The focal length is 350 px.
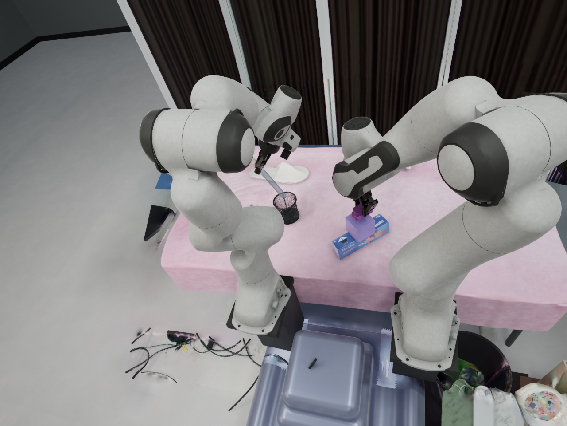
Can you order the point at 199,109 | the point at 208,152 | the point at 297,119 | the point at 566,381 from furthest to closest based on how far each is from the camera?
the point at 297,119
the point at 566,381
the point at 199,109
the point at 208,152

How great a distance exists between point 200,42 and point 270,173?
70.2 centimetres

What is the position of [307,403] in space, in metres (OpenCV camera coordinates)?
(0.064, 0.503, 0.931)

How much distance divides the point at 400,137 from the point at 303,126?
1.375m

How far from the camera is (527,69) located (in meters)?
1.356

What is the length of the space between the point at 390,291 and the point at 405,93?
3.342ft

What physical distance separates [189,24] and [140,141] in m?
1.162

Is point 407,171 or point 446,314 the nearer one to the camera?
point 446,314

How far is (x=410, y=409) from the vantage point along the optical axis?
118.2 centimetres

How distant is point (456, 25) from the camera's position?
1396 mm

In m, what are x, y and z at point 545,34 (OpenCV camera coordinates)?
(0.929, -0.631, 1.249)

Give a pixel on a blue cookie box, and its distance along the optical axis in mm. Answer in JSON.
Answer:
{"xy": [347, 243], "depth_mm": 1197}

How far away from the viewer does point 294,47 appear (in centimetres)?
166.1

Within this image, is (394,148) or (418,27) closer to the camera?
(394,148)

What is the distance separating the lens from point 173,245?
1411mm

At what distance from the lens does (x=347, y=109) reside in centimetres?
177.7

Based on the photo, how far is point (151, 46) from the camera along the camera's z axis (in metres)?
1.430

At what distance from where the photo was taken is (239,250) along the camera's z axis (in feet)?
3.267

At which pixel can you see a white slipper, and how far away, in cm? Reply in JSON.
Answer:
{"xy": [297, 175], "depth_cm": 151.7}
